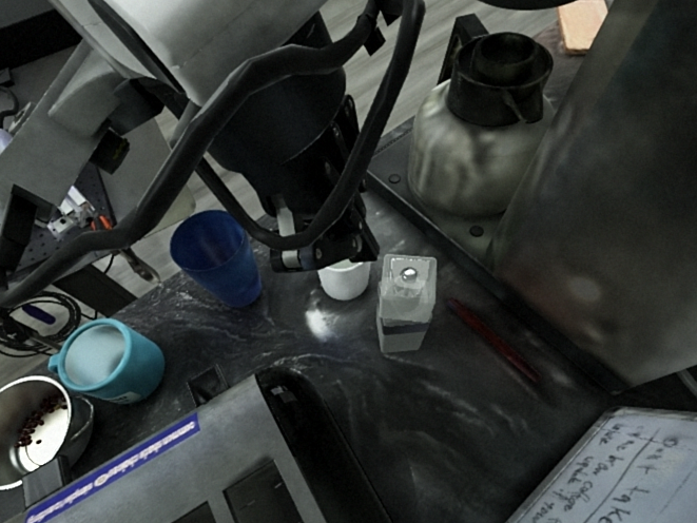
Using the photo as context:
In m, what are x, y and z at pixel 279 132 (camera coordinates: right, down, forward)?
(-0.029, -0.050, 0.153)

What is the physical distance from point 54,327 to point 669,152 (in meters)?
1.886

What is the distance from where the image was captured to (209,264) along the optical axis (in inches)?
18.36

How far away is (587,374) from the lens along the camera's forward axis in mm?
422

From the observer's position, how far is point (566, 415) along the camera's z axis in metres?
0.399

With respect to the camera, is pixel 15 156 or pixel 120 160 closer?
pixel 15 156

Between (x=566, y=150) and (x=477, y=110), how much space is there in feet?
0.507

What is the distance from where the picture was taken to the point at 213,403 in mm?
244

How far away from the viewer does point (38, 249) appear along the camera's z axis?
26.72 inches

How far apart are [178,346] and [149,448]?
24.6cm

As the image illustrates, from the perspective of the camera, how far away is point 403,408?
0.406 metres

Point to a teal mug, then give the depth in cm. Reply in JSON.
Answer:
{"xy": [111, 346], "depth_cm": 42.3}

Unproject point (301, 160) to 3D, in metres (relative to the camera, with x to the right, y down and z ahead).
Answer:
(-0.025, -0.047, 0.182)

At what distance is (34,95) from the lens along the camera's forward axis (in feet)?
3.148

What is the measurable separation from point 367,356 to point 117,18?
0.403 meters

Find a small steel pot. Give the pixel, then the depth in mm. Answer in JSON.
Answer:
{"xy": [65, 432], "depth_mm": 349}

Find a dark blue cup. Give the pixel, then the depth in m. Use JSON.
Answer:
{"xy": [199, 253], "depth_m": 0.446}

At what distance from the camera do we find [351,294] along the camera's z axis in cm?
46.9

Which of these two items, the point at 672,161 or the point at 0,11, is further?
the point at 0,11

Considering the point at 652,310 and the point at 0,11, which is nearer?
the point at 652,310
